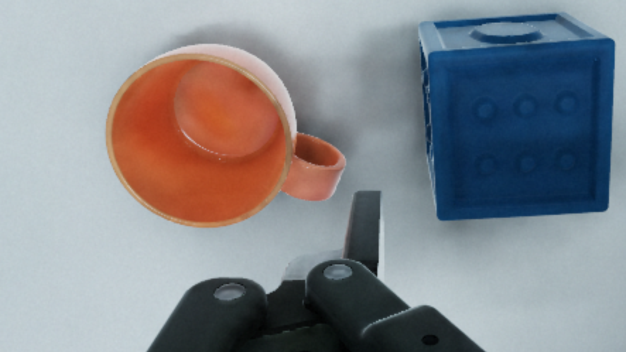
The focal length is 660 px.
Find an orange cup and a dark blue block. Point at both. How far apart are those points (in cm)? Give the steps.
Orange cup: at (208, 101), depth ≈ 24.2 cm
Dark blue block: at (543, 94), depth ≈ 19.3 cm
Gap in the image plane ≈ 11.3 cm
Depth gap = 24.2 - 19.3 = 4.9 cm
Distance = √(gap in the image plane² + depth gap²) = √(11.3² + 4.9²) = 12.3 cm
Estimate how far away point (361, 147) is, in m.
0.25
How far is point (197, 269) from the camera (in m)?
0.27
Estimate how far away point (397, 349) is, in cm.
8.9
